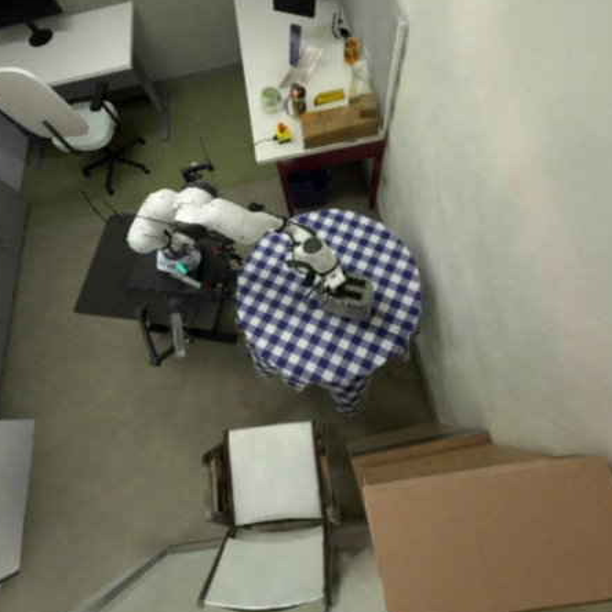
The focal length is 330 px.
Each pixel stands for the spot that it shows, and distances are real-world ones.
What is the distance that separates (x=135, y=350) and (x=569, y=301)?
8.247 feet

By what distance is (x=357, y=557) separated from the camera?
1435 millimetres

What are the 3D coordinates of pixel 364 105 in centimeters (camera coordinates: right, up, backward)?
(31.6, 111.7, -180.4)

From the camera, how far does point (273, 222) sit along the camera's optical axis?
3.723 feet

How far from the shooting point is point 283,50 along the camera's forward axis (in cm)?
219.6

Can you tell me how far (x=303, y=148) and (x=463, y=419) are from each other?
1699 millimetres

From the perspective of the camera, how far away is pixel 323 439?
1.535 m

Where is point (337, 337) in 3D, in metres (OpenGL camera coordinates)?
(0.137, -0.144, -1.535)

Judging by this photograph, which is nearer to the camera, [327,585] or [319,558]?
[327,585]

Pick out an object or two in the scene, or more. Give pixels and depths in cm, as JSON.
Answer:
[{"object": "chair", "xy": [281, 465], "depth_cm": 155.8}, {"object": "long carton", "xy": [319, 127], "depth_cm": 185.0}]

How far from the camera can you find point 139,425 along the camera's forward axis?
7.290 ft

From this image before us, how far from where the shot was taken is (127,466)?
214.5cm

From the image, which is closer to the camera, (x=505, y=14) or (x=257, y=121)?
(x=505, y=14)

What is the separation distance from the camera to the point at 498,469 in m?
0.794

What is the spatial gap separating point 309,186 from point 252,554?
2.169 metres

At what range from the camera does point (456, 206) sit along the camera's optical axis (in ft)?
4.111

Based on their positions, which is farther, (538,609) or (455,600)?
(538,609)

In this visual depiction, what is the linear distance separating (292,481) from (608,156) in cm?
157.0
